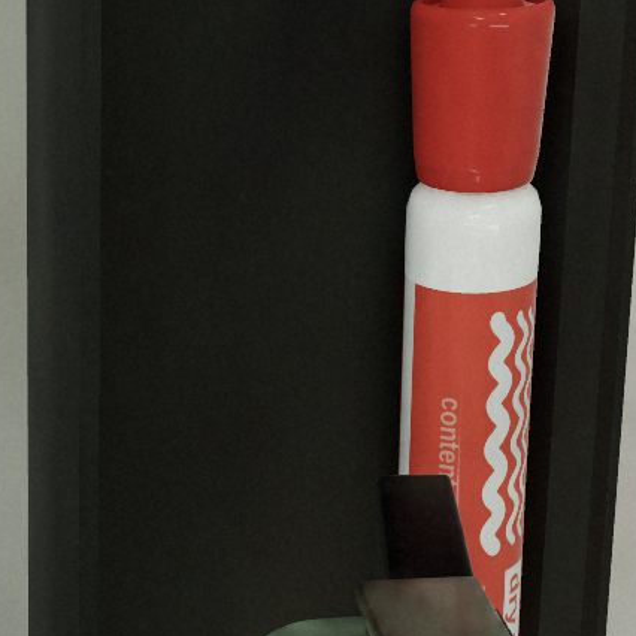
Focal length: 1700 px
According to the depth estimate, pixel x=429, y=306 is 9 inches from the camera.
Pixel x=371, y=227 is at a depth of 9 inches.
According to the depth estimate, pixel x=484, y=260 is 8 inches from the camera.
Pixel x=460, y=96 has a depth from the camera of 8 inches.
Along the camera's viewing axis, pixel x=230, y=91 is 8 inches out.
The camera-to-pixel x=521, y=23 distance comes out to 8 inches.
